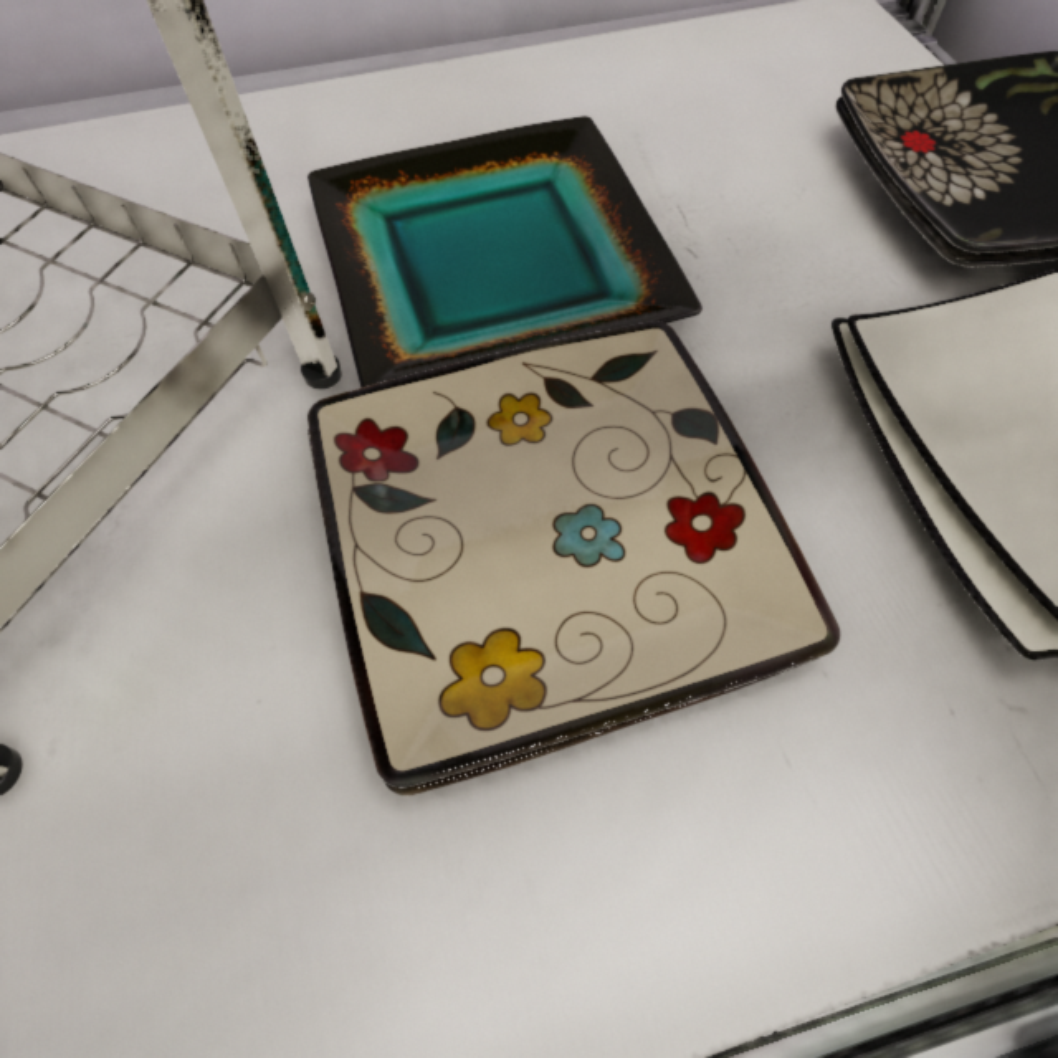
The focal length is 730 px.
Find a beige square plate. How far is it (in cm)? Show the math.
Pixel: (468, 609)
Opposite edges: (337, 601), (763, 479)
Apparent size = sqrt((763 - 337)^2 + (601 - 479)^2) = 443 px
Actual size ≈ 21.6 cm
Depth = focal length * actual size / apparent size = 730 * 21.6 / 443 = 35.6 cm
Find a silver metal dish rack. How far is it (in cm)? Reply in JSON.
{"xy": [242, 177], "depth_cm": 32.0}
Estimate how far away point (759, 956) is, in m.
0.290
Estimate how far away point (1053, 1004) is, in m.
0.280
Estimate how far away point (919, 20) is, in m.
0.694
